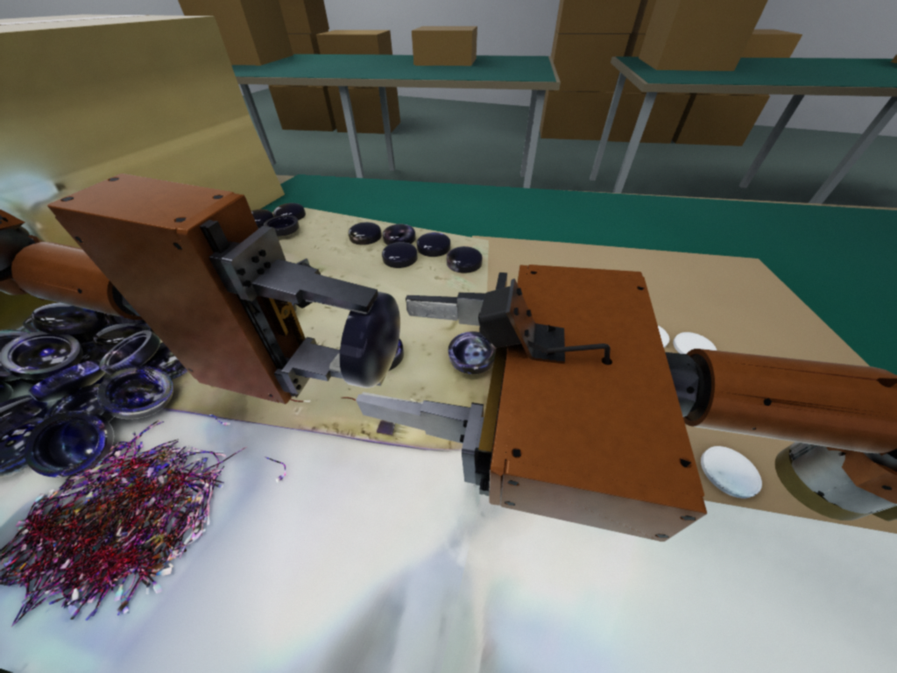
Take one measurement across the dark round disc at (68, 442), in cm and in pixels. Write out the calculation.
Physical size ≈ 6.4 cm
Edges: (61, 412), (76, 474)
Size in pixels = √((76 - 61)² + (474 - 412)²) = 64 px
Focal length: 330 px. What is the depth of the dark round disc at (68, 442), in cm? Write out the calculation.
Depth = focal length · physical size / size in pixels = 330 · 6.4 / 64 = 33.0 cm
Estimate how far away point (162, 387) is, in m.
0.407
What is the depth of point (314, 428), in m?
0.375
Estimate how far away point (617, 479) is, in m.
0.136
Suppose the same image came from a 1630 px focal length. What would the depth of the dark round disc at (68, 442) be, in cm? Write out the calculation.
Depth = focal length · physical size / size in pixels = 1630 · 6.4 / 64 = 163.0 cm
